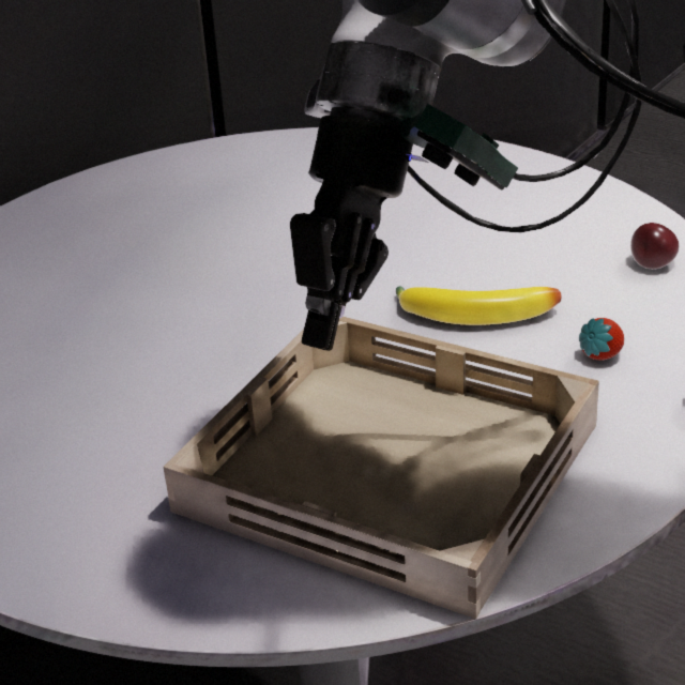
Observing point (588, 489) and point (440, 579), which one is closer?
point (440, 579)

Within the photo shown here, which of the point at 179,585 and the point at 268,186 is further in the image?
the point at 268,186

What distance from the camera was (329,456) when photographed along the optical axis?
119.3cm

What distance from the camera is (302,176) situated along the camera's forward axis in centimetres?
170.5

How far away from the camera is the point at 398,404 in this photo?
125.5 centimetres

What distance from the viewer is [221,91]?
211.0cm

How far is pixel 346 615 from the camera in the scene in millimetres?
1029

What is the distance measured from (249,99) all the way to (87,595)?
1.281 meters

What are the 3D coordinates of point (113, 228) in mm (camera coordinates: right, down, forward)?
(-290, -145, 1611)

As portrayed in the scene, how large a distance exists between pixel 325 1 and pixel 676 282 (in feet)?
3.595

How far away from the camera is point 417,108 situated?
95.4 cm

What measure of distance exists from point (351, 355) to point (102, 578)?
0.369 meters

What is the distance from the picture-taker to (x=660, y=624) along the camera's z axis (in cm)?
200.2

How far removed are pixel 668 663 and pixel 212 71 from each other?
3.935 ft

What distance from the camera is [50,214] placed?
65.08 inches

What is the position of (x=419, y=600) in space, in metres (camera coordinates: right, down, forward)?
(0.063, 0.211, 1.038)

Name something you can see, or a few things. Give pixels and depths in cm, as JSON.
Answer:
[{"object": "red strawberry", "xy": [604, 337], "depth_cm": 128.0}, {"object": "wooden tray", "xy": [350, 441], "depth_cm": 121.0}, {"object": "dark red plum", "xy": [647, 246], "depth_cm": 142.9}, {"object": "yellow banana", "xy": [434, 299], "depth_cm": 136.1}]

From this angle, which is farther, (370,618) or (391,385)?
(391,385)
